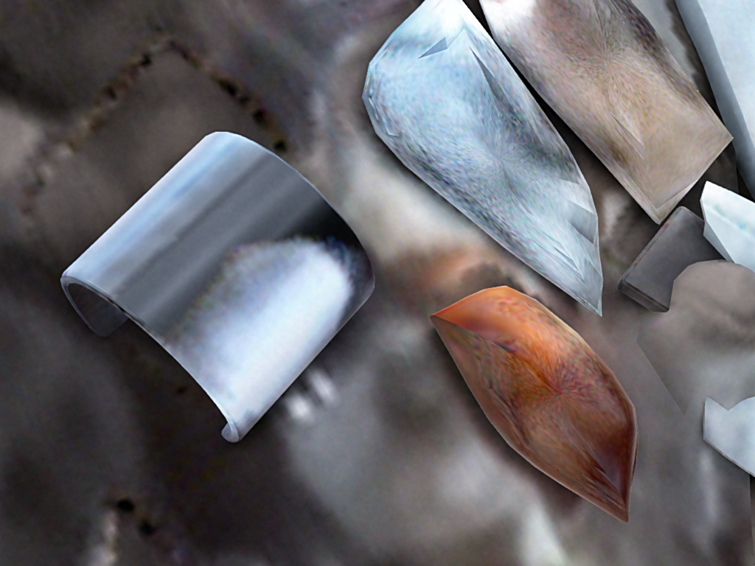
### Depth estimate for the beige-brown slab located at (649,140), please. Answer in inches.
11.1

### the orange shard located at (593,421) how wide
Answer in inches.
1.1

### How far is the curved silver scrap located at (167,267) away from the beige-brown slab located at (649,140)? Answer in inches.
5.1

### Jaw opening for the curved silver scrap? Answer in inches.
1.9

